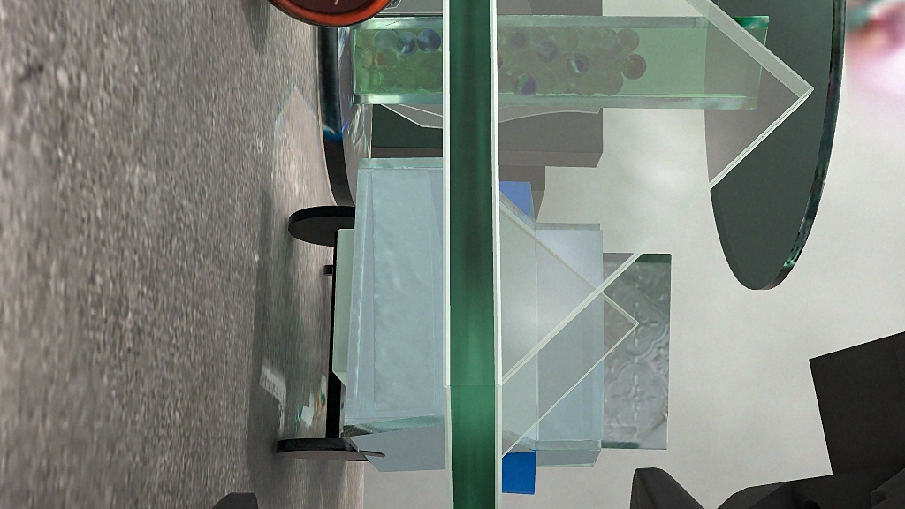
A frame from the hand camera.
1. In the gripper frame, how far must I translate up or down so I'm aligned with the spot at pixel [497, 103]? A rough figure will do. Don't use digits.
Up: four centimetres
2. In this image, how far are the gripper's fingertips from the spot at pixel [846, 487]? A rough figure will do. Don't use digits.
Ten centimetres
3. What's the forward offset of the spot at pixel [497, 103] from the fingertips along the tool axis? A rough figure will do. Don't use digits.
Two centimetres
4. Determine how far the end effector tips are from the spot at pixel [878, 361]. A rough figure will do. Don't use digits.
Thirteen centimetres
